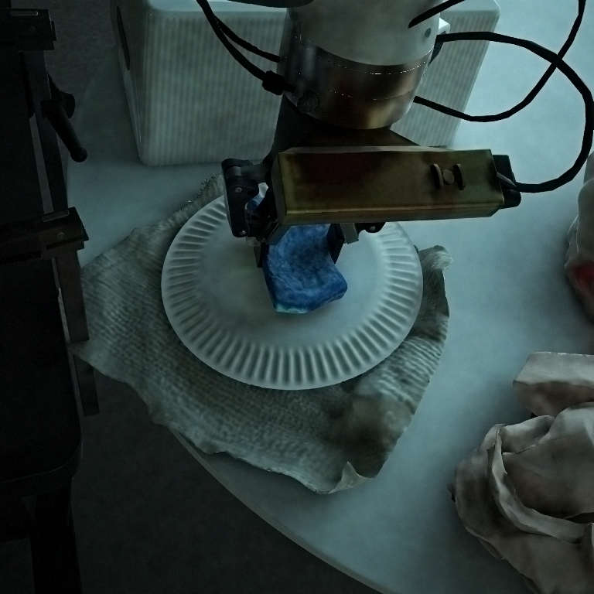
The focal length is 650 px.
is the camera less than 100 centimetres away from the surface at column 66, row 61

no

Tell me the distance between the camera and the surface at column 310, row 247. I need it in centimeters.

about 54.5 centimetres

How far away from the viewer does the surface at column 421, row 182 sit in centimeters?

about 37.4 centimetres

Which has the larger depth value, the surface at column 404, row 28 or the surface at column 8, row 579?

the surface at column 8, row 579

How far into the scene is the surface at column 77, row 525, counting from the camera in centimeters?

about 116.6 centimetres

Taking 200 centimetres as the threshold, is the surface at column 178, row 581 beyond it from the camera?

no

